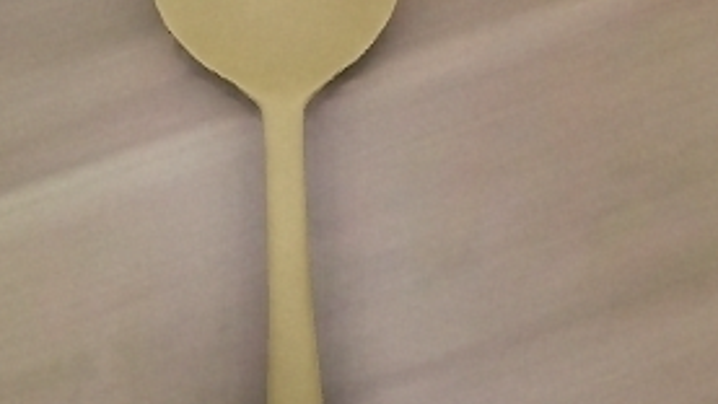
Work out how far the spot at pixel (667,309) is from the camera's viewpoint. In centimeters, please. -> 13.3 cm
How far does the camera sit from the spot at pixel (76,42), in centimeters? -> 13.5 cm
what depth is the spot at pixel (504,195) at
In centimeters, please. -> 13.5 cm
The spot at pixel (164,231) and the spot at pixel (76,42): distance, in centimeters? -> 3.5 cm
Tell me how far into the scene the spot at pixel (234,224) sits, measured from the camera. In centimeters, please. -> 13.1 cm
What distance separates the spot at pixel (688,110) from the camera, in centimeters? -> 14.0 cm
How far back from the lens is the spot at pixel (483,255), in centimeters? -> 13.3 cm
